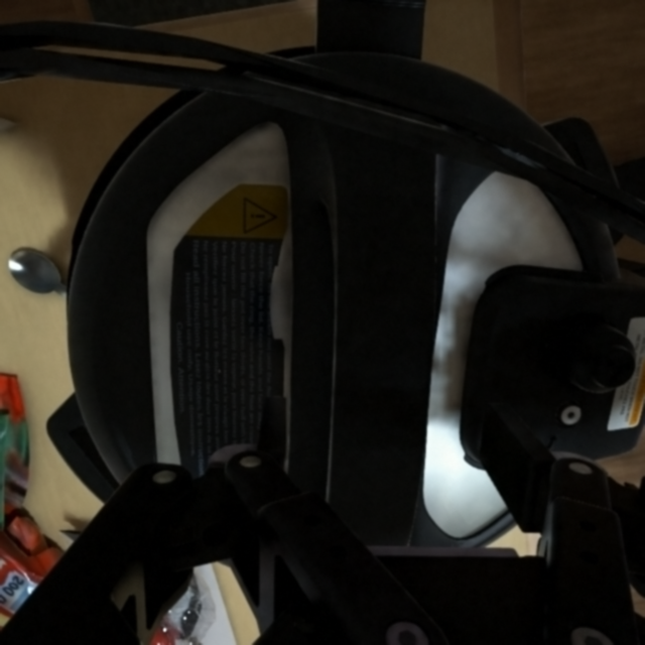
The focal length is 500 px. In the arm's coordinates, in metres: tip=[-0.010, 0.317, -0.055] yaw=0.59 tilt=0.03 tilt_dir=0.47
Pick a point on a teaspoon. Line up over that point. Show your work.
Teaspoon: at (35, 275)
Going straight down, the gripper lands at: (377, 408)
Gap right in the picture ≈ -0.265 m
Gap up in the picture ≈ -0.014 m (as if seen from straight overhead; perspective puts the point's pixel above the landing spot)
Picture right, in the arm's axes = (cos(yaw), sin(yaw)) = (cos(0.59), sin(0.59)) = (0.831, 0.556)
Picture up, in the arm's axes = (-sin(yaw), cos(yaw)) = (-0.556, 0.831)
Move = gap right × picture right + gap up × picture up = -0.265 × (0.831, 0.556) + (-0.014) × (-0.556, 0.831) = (-0.212, -0.159) m
Goal = tip + move = (-0.010, 0.317) + (-0.212, -0.159) = (-0.222, 0.158) m
Length of the move = √((-0.212)² + (-0.159)²) = 0.265 m
Lined up before moving (within 0.02 m)? 0.265 ≥ 0.02, so no
